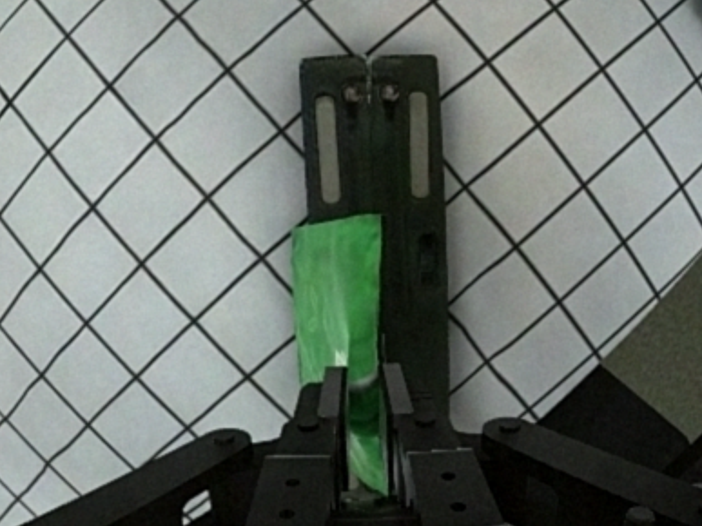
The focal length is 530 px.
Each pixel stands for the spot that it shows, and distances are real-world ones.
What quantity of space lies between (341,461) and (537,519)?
49 millimetres

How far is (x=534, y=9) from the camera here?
0.220 meters

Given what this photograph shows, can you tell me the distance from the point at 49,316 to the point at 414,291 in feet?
0.615

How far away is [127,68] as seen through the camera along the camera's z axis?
0.223m

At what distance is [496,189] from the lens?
23.6 centimetres

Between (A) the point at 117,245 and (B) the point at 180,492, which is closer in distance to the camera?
(B) the point at 180,492

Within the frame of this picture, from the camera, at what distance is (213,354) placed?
249 millimetres

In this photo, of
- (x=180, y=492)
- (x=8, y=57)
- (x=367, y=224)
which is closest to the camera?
(x=180, y=492)

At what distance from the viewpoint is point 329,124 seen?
0.706ft

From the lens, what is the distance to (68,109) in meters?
0.225

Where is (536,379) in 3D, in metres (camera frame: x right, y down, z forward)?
(0.095, 0.060, 0.255)

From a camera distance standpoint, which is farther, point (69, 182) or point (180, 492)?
point (69, 182)

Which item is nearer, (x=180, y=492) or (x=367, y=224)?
(x=180, y=492)

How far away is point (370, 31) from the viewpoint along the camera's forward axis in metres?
0.222

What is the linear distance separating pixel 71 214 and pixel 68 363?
0.079m

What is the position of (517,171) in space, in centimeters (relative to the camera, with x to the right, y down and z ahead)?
(7.8, -4.3, 23.5)

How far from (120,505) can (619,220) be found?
246 mm

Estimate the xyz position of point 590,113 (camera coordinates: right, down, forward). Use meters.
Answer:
(0.116, -0.073, 0.230)

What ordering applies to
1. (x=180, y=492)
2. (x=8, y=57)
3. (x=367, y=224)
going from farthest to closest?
(x=8, y=57)
(x=367, y=224)
(x=180, y=492)

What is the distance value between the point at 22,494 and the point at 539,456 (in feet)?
1.045

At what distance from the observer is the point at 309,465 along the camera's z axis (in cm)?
8.8

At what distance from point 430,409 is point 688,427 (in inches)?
50.65

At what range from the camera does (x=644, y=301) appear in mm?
248
